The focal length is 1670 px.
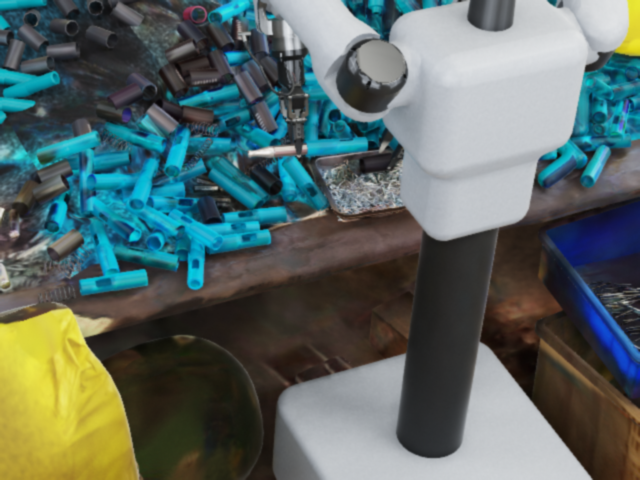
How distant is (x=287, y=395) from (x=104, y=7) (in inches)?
34.80

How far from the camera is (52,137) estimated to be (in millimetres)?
3155

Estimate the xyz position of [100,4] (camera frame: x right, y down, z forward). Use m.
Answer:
(-0.452, -0.485, 3.444)

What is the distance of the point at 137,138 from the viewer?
3092 mm

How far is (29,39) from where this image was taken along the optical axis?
3.358 metres

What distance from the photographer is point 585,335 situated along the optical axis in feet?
11.094

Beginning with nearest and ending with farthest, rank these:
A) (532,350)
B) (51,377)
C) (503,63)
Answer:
(503,63), (51,377), (532,350)

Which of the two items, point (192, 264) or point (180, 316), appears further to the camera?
point (180, 316)

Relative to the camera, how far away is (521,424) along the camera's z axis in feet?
10.663

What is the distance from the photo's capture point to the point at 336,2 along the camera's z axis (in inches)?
102.74

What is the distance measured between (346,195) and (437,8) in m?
0.592

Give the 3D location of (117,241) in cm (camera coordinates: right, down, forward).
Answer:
(-36.4, 0.3, 300.6)

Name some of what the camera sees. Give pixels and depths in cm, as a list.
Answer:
- blue sleeve (261, 236): 303.5 cm
- black sleeve (371, 164): 317.9 cm

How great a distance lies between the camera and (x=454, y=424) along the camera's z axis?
312.2 centimetres

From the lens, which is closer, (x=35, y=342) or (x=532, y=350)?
(x=35, y=342)

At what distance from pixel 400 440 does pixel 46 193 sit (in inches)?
32.12

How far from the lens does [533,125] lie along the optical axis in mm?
2672

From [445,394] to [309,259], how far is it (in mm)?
351
